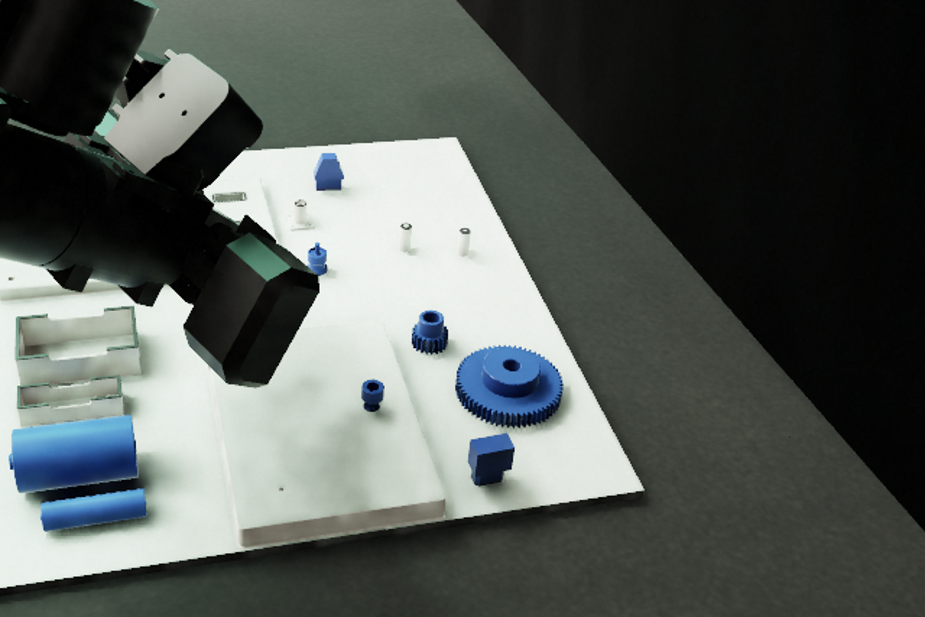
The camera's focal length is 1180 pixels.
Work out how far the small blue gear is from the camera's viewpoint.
Around 0.709 m.
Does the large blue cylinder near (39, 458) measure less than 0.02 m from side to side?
No.
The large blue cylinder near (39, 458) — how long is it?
Around 0.063 m.
